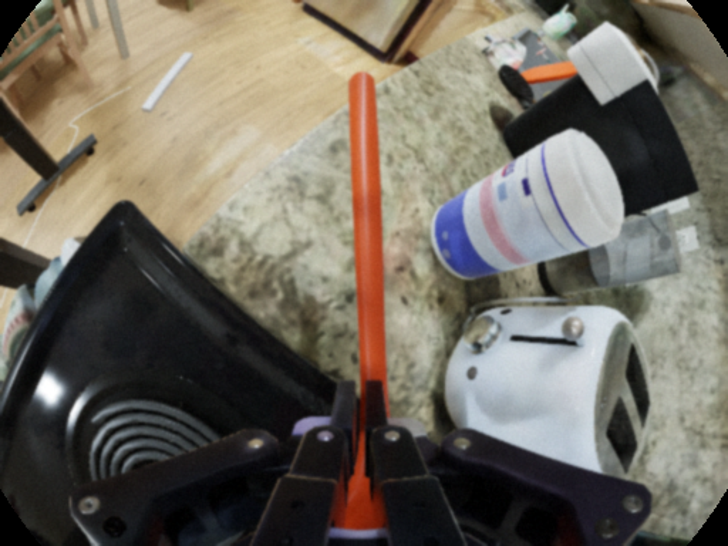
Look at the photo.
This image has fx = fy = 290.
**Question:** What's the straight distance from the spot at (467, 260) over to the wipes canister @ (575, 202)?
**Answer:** About 14.8 centimeters.

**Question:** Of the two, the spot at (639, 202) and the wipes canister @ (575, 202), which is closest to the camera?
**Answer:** The wipes canister @ (575, 202).

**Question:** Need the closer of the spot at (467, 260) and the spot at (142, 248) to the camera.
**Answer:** The spot at (142, 248).

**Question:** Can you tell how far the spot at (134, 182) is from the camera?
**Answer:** About 93.2 centimeters.

